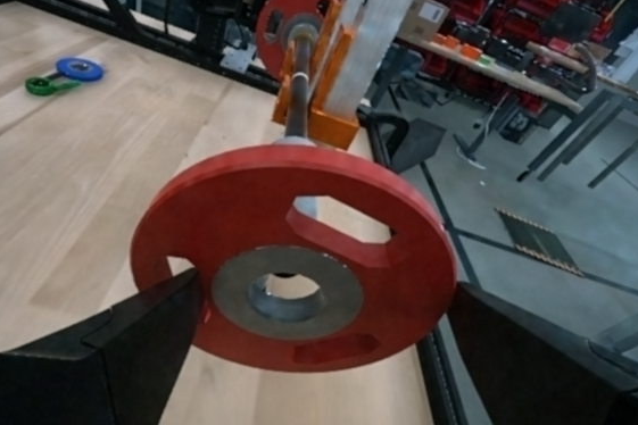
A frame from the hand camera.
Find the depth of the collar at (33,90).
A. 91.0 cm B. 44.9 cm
B. 44.9 cm
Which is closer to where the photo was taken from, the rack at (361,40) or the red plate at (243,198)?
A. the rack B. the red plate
B. the red plate
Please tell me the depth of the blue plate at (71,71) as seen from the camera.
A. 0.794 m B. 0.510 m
B. 0.510 m
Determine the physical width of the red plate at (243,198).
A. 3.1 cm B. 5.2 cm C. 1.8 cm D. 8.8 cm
D. 8.8 cm
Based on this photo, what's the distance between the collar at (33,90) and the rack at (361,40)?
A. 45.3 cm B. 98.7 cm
A. 45.3 cm
